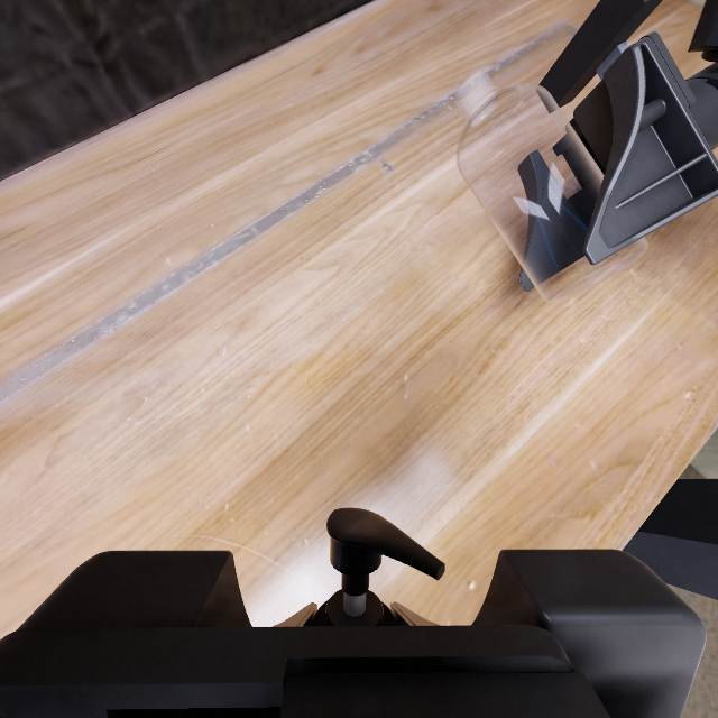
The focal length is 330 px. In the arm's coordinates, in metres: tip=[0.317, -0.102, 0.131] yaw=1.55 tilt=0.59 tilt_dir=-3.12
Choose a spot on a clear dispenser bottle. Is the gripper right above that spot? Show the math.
Clear dispenser bottle: at (514, 162)
Going straight down, the gripper lands at: (354, 546)
Error right in the image ≈ 0.104 m
Error up in the image ≈ 0.246 m
Image right, in the arm's axes = (cos(yaw), sin(yaw)) = (cos(1.55), sin(1.55)) = (0.021, 1.000)
Image up, in the arm's axes = (-sin(yaw), cos(yaw)) = (-1.000, 0.021)
Move = error right × image right + error up × image up = 0.104 × (0.021, 1.000) + 0.246 × (-1.000, 0.021) = (-0.244, 0.109) m
New position = tip + move = (0.317, -0.102) + (-0.244, 0.109) = (0.073, 0.007) m
Distance to move = √((-0.244)² + 0.109²) = 0.267 m
Lined up (within 0.02 m)? 0.267 ≥ 0.02, so no
